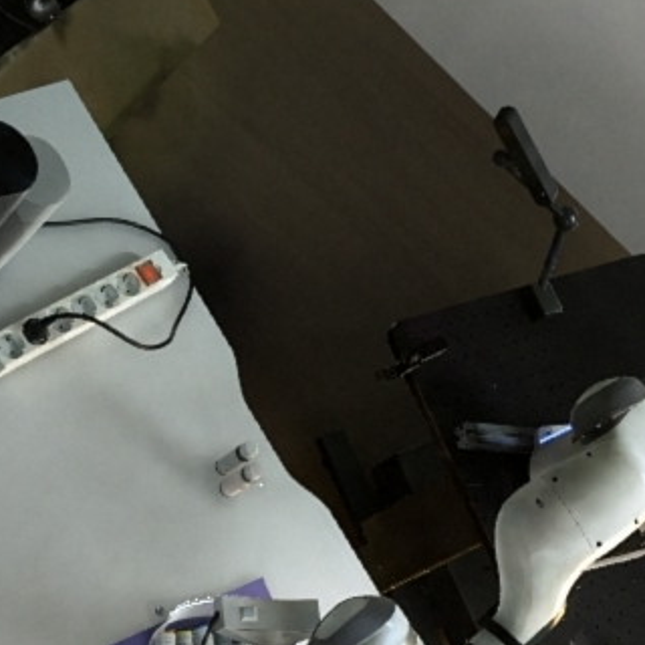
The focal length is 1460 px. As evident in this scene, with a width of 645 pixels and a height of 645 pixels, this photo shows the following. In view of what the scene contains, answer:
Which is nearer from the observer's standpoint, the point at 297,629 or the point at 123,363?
the point at 297,629

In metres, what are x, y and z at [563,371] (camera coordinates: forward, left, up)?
(2.428, -0.398, -0.081)

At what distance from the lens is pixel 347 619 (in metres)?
1.613

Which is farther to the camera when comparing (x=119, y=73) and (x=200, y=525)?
(x=119, y=73)

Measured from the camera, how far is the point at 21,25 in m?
2.622

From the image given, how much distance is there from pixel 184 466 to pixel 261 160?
1501 mm

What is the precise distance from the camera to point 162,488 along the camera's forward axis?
195.4 centimetres

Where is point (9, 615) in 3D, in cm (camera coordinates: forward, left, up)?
(176.0, 37.3, -34.7)

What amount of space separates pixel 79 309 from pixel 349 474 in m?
1.195

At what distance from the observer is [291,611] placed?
171.0 cm

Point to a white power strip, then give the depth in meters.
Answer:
[113, 301], 2.004 meters

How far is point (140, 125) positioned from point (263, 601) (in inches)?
67.95

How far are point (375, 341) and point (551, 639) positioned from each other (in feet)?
4.151

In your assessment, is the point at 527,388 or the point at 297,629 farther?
the point at 527,388

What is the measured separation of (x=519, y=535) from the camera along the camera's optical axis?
161.9cm

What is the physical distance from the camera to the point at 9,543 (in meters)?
1.798

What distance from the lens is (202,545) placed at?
76.91 inches

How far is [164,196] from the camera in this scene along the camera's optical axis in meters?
3.163
